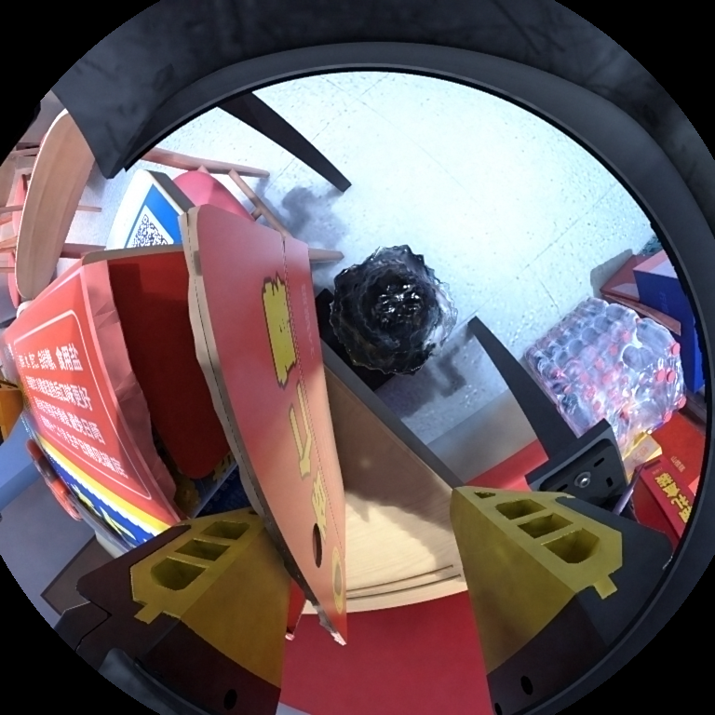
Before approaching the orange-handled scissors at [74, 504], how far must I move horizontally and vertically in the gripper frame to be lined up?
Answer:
Left: 22.1 cm, down: 6.7 cm.
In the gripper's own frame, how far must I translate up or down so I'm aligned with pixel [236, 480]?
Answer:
Down: 2.1 cm.
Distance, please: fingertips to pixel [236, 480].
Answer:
Approximately 7.8 cm.
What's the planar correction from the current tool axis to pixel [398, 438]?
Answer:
Right: 2.5 cm, down: 3.7 cm.
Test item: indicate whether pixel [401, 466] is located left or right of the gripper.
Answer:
Right.
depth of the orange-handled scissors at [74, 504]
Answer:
Approximately 11.4 cm.
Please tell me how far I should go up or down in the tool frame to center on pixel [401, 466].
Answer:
Down: 6.4 cm.
